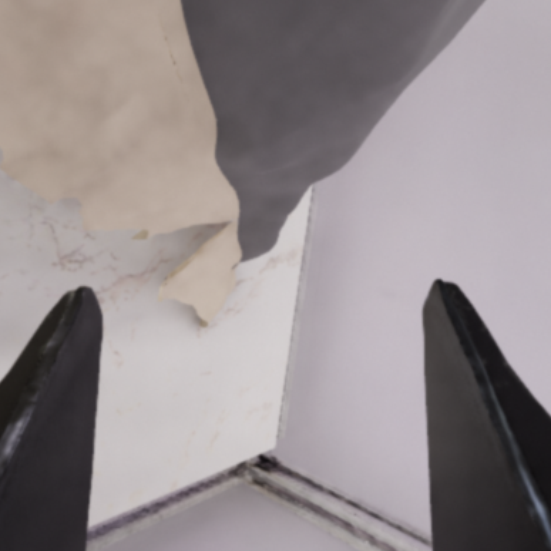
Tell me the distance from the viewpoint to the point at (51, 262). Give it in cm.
25.8 cm
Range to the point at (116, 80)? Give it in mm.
73 mm
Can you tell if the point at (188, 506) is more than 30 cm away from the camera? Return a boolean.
true
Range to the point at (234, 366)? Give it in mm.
399 mm
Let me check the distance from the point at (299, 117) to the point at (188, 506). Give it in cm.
41.7 cm
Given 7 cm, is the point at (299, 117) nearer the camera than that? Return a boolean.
false
